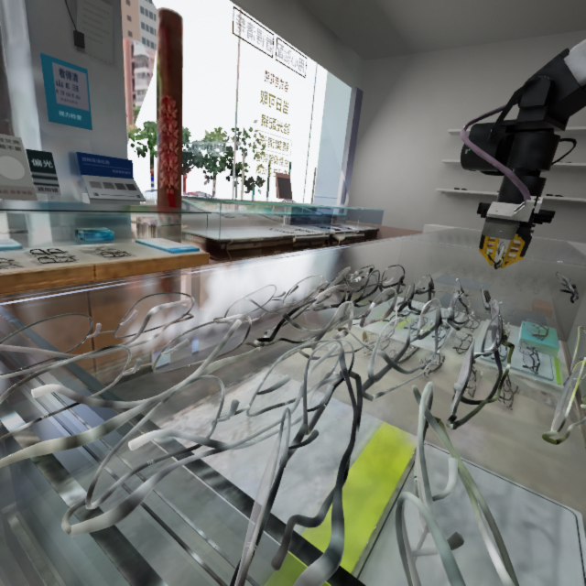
please estimate depth for pixel 15,430
0.140m
Quick check: how far is pixel 15,430 from the eyeglasses at 565,404?
0.251m
Pick the nearer of pixel 240,356 and the eyeglasses at 565,404.
The eyeglasses at 565,404
Is pixel 163,394 more distant from the camera than 0.07m?
Yes
Which of the two, pixel 263,508 or pixel 472,129, is further from the camera?
Pixel 472,129
what's the real distance pixel 263,508 to pixel 163,394
0.098m
